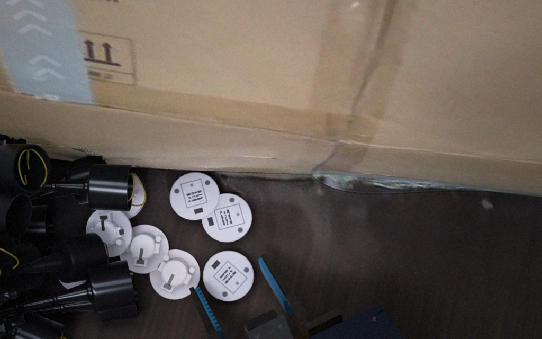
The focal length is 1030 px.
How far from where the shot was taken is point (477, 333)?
2.606 ft

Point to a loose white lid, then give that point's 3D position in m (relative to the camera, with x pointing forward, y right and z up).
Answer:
(175, 265), at (0.787, -0.073, -0.073)

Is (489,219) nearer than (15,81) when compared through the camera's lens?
No

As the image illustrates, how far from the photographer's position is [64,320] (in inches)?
30.79

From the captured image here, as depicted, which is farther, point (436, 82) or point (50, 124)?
point (50, 124)

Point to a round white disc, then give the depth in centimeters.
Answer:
(226,270), 78.8 centimeters

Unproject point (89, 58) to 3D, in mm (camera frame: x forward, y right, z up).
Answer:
(593, -105, 64)

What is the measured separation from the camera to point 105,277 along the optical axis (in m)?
0.73

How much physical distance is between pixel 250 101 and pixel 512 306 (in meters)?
0.31

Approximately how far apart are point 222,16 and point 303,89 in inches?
3.00

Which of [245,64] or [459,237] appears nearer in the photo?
[245,64]

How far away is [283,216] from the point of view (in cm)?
81.3

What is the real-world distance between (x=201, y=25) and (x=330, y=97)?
9.2cm

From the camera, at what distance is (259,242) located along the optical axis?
80.6 centimetres

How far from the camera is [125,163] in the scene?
79.7 cm

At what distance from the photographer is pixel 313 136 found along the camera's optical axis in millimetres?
643

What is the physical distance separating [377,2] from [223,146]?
0.21 m

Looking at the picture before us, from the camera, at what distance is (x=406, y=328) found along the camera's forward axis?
793 mm

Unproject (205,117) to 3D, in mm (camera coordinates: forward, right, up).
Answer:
(639, -41, 32)
